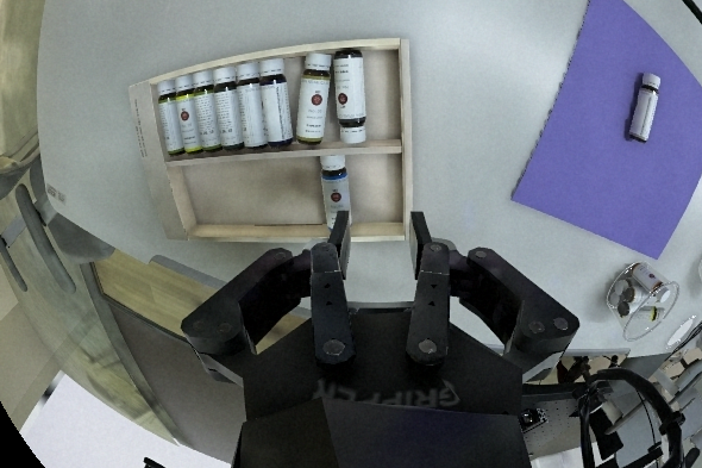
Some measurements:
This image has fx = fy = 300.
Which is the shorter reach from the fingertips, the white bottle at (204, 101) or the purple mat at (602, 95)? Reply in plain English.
The white bottle is the nearer one.
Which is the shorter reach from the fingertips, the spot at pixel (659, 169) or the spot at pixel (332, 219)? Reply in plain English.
The spot at pixel (332, 219) is the nearer one.
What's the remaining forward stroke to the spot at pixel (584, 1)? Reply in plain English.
About 11 centimetres along the axis.
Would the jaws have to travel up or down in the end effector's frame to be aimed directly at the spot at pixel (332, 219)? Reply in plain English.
The gripper should go down.
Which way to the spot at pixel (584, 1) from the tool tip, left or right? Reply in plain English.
From what I can see, right.
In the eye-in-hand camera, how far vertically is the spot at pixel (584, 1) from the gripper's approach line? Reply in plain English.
The spot at pixel (584, 1) is 18 centimetres up.
